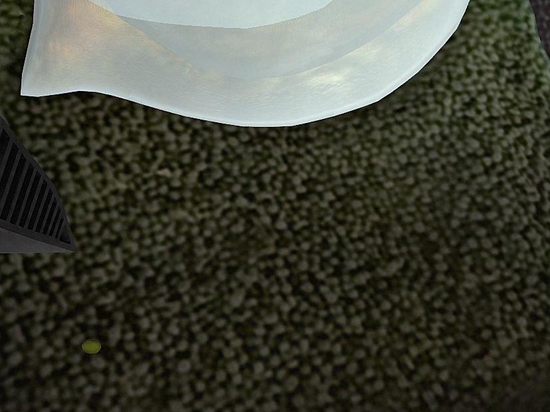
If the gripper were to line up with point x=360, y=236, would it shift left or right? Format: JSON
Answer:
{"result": "right"}
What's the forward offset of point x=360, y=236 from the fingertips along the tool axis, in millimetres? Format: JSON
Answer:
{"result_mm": 97}
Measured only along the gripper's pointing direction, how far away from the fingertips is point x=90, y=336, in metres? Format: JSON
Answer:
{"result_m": 0.056}
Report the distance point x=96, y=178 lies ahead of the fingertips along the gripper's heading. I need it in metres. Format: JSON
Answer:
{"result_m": 0.069}
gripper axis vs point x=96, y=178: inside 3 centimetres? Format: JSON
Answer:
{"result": false}
